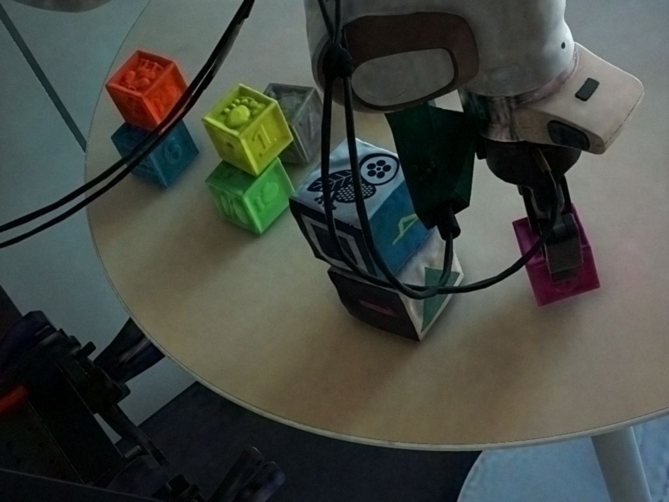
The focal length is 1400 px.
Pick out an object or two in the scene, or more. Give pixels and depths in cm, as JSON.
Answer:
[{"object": "green block", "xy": [249, 210], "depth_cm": 132.7}, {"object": "yellow block", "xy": [249, 144], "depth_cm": 130.5}]

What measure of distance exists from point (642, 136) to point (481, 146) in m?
0.290

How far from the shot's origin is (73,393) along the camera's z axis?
4.562ft

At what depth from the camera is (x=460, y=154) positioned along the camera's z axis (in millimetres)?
1019

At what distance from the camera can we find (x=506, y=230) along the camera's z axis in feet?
4.166

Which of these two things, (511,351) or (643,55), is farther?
(643,55)

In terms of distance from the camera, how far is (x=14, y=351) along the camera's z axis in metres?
1.395

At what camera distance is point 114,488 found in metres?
1.237

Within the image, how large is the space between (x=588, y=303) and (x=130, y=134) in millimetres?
501

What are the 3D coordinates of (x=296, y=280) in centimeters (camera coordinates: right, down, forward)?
(-3.5, 2.8, 130.4)

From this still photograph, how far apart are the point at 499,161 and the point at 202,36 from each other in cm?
60.6

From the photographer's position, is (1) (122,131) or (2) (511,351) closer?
(2) (511,351)

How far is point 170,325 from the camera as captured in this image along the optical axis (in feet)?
4.314

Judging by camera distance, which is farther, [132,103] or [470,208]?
[132,103]

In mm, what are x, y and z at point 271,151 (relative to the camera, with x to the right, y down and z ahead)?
(-60, -94, 1330)

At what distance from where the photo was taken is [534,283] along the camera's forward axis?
115.6 centimetres

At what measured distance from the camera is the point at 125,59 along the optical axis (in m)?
1.584

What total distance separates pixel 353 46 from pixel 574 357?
37.1 cm
